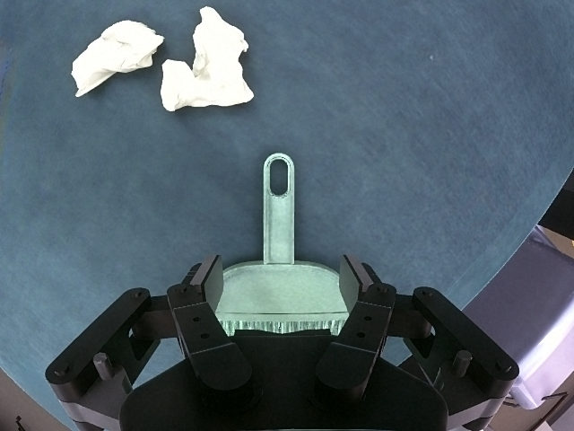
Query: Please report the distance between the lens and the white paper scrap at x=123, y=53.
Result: 15.0 cm or so.
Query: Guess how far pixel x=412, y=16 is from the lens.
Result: 16.6 cm.
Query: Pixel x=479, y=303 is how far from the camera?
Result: Roughly 36.9 cm from the viewpoint.
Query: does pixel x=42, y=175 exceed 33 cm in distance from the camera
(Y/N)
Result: N
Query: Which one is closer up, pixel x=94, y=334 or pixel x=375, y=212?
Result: Pretty sure it's pixel x=94, y=334.
